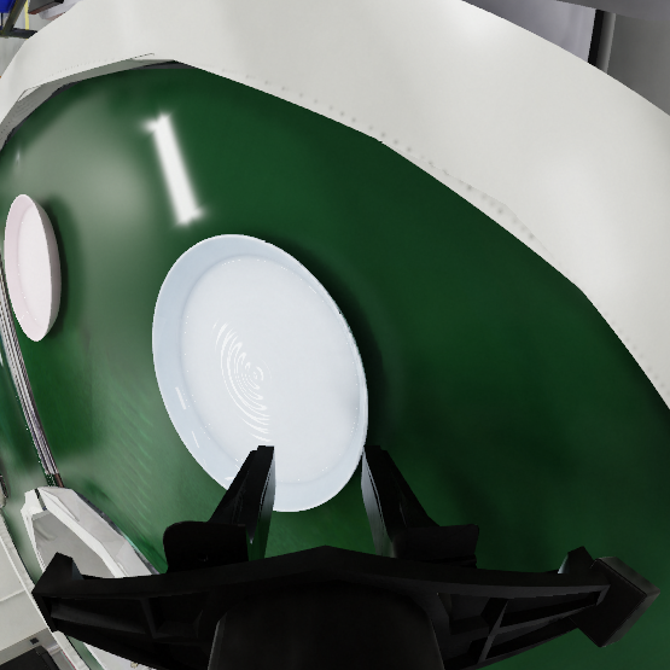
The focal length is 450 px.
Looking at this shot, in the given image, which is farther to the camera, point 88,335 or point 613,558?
point 88,335

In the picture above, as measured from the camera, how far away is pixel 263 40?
19.2 centimetres

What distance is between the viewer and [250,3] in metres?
0.19

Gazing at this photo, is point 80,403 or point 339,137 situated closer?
point 339,137

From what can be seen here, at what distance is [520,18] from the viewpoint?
1.302ft

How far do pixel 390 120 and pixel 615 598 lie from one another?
0.19 m

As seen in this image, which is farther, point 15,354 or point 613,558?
point 15,354

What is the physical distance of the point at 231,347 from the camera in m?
0.29

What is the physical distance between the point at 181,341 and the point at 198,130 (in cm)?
15.2

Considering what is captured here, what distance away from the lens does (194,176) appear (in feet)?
0.94

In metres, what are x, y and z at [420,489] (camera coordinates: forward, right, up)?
(0.244, 0.049, -0.087)

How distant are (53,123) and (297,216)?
0.37 m

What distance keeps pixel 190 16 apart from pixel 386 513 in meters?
0.28

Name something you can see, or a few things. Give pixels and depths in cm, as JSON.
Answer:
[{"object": "light blue plate", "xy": [254, 353], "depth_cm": 28.4}, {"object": "pale pink plate", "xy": [38, 314], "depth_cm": 49.0}]

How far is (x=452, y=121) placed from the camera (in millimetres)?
156

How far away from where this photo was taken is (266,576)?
92mm

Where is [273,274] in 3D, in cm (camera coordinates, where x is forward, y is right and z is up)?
(26.3, -3.6, 3.5)

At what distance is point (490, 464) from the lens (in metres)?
0.22
